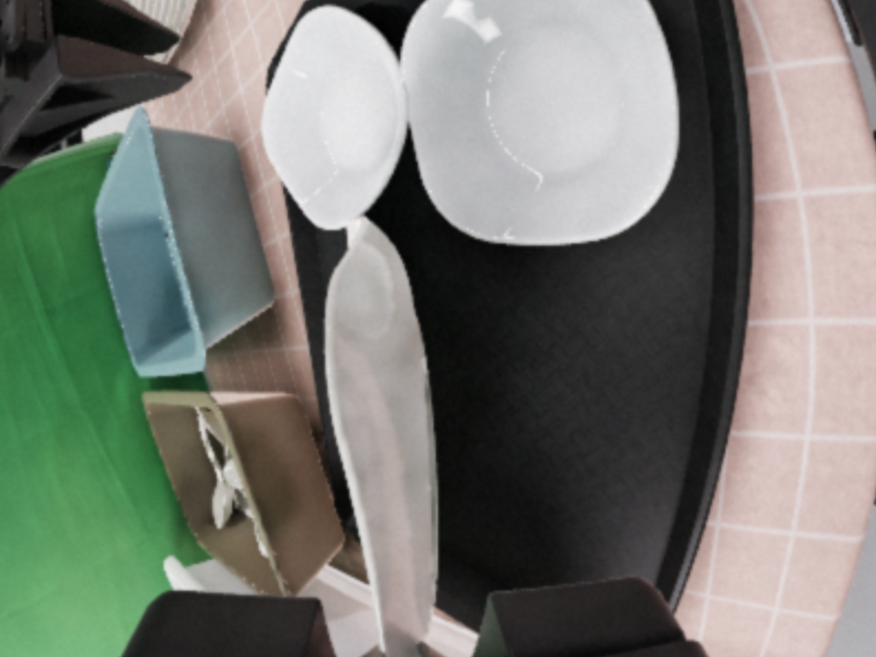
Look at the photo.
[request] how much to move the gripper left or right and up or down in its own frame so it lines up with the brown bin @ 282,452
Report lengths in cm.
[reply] Shift 9.6 centimeters to the left and 6.7 centimeters down.
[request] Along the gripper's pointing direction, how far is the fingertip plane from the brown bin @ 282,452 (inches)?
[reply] I'd say 10.6 inches.
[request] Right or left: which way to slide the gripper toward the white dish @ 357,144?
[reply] Looks like left.
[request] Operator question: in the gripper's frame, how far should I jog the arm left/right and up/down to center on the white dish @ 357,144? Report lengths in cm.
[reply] Aligning the claw with the white dish @ 357,144 in the gripper frame takes 2.4 centimeters to the left and 17.6 centimeters up.
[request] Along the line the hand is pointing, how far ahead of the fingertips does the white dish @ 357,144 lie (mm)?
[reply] Roughly 205 millimeters ahead of the tips.
